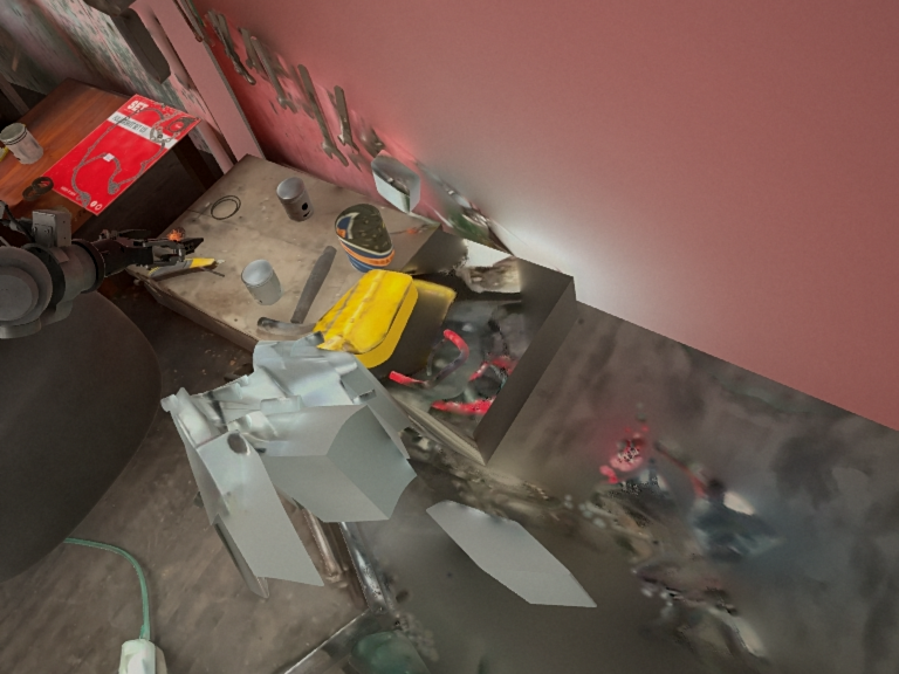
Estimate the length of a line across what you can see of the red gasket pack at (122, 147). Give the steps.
Real size: about 29.9 cm
Opposite edges: (66, 198), (168, 106)
Apparent size = sqrt((168 - 66)^2 + (198 - 106)^2) = 137 px
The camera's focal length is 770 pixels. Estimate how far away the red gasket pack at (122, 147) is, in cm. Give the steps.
Depth = focal length * real size / apparent size = 770 * 29.9 / 137 = 168.1 cm
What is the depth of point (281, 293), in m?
1.42
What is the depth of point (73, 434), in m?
1.23
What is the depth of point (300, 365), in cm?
112.6
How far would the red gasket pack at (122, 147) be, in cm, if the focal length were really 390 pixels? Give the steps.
Depth = focal length * real size / apparent size = 390 * 29.9 / 137 = 85.1 cm
